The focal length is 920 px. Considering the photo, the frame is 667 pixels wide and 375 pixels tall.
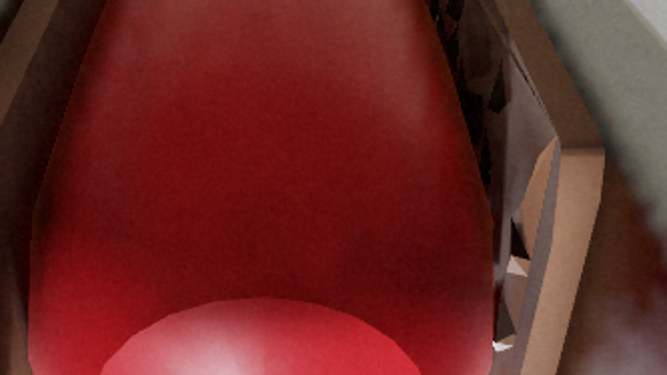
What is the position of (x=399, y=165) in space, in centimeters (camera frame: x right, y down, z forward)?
(0.3, -0.1, 4.0)

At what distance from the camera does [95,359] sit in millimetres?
38

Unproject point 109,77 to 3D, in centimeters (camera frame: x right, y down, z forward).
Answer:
(-1.1, -0.6, 4.6)

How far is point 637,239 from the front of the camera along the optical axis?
3.7cm

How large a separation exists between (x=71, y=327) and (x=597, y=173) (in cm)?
2.4

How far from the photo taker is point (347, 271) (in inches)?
1.47

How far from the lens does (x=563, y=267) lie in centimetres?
4.3

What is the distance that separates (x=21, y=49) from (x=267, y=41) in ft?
0.046

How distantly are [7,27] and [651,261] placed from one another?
0.121 feet

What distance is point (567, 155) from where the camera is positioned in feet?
0.134

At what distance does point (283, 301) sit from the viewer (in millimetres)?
36

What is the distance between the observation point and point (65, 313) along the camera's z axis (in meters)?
0.039

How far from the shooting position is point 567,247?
43 millimetres

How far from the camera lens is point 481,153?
2.09 inches

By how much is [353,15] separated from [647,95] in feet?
0.051

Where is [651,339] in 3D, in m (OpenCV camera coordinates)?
(0.012, 0.006, 0.036)
